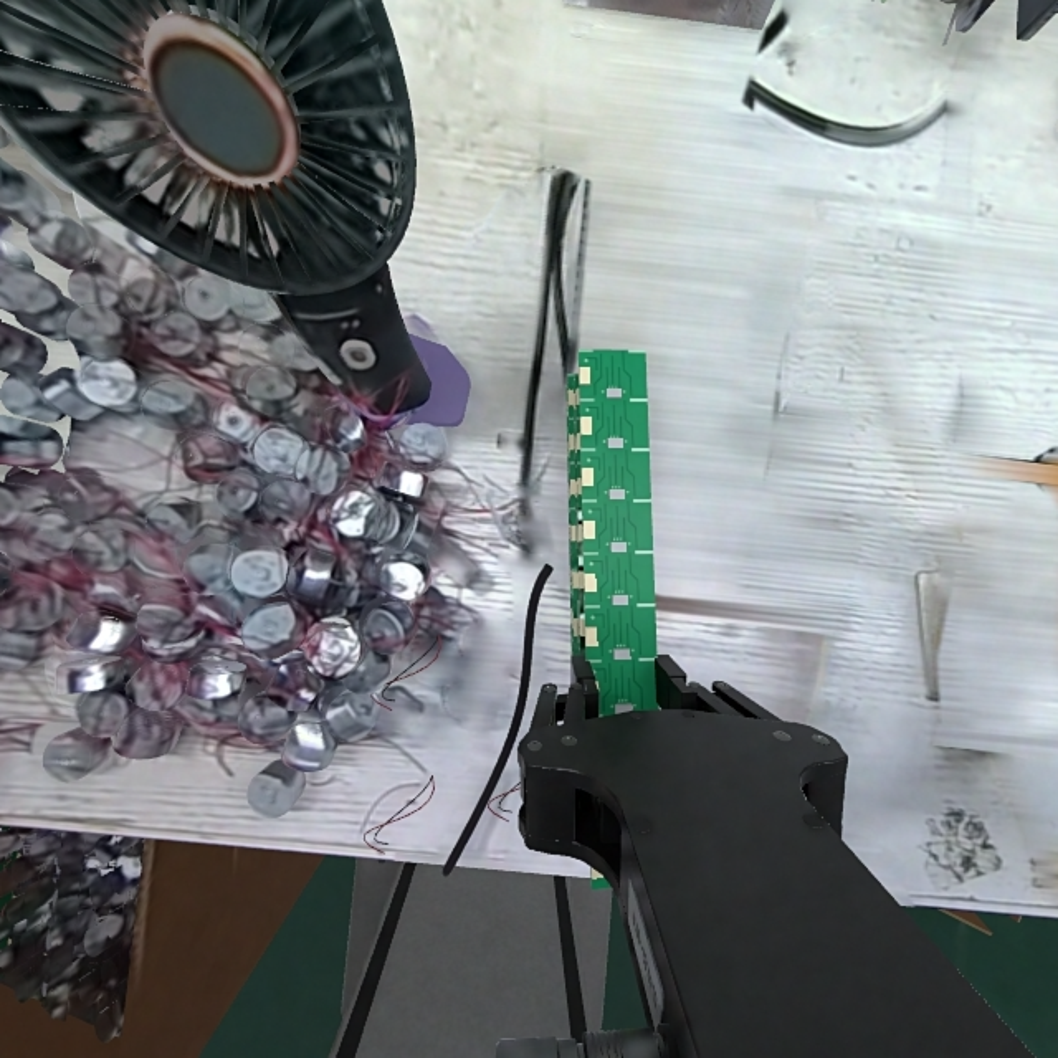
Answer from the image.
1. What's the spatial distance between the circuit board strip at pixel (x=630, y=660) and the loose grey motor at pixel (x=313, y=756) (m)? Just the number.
0.156
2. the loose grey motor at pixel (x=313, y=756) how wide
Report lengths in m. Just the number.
0.023
